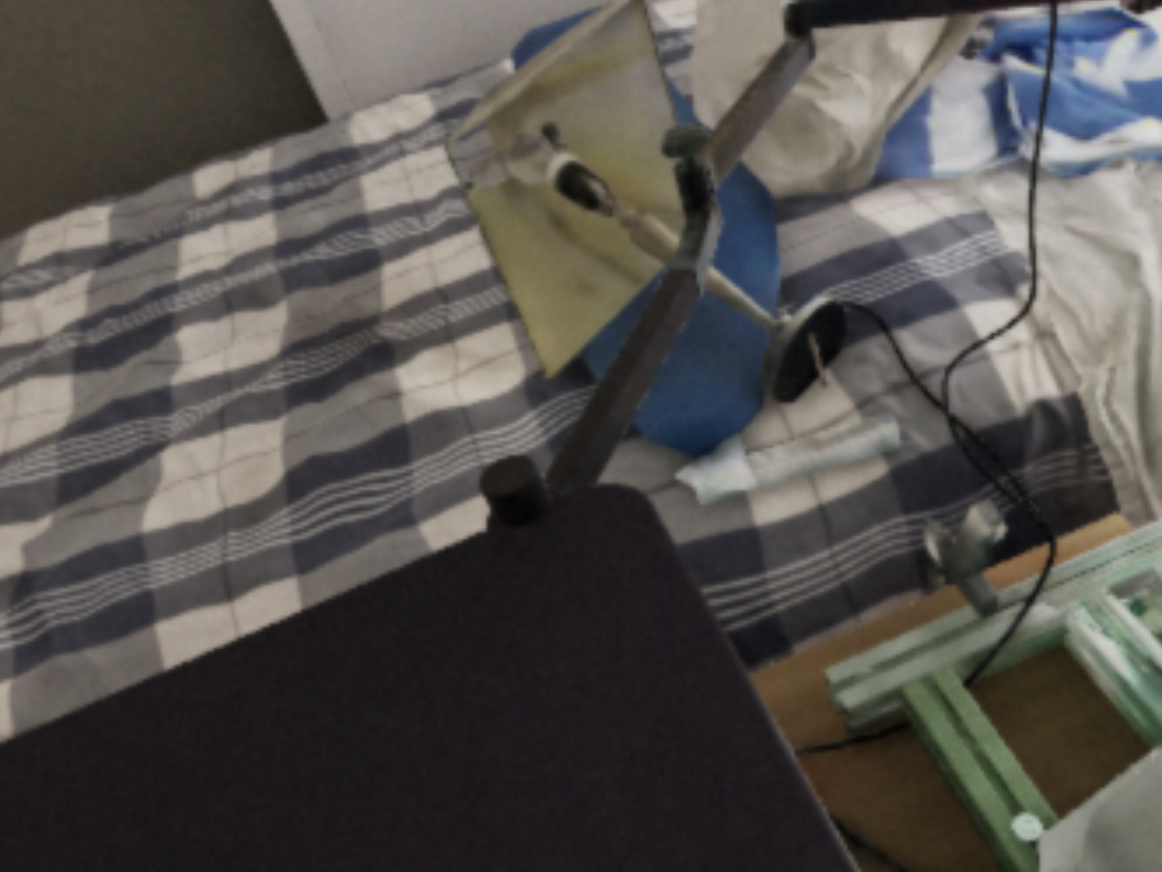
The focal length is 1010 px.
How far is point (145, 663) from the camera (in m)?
1.019
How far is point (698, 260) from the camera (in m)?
0.710
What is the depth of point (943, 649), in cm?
69.4
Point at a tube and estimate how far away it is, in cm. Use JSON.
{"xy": [817, 457], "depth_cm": 100.9}
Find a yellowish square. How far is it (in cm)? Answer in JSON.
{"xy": [593, 183], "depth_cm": 103.9}
